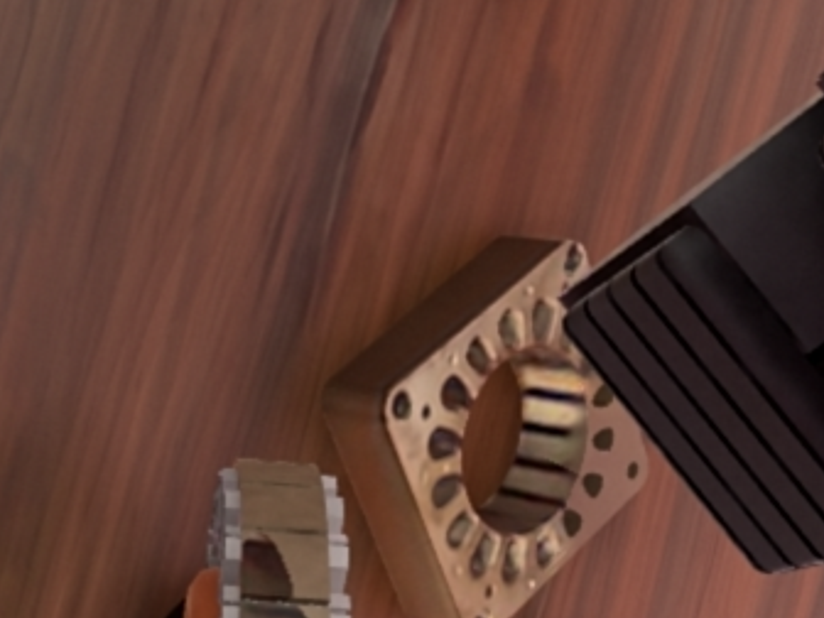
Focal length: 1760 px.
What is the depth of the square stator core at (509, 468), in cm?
44.7
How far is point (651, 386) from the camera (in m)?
0.106
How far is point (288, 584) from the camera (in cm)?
29.0
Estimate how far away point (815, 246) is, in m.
0.093
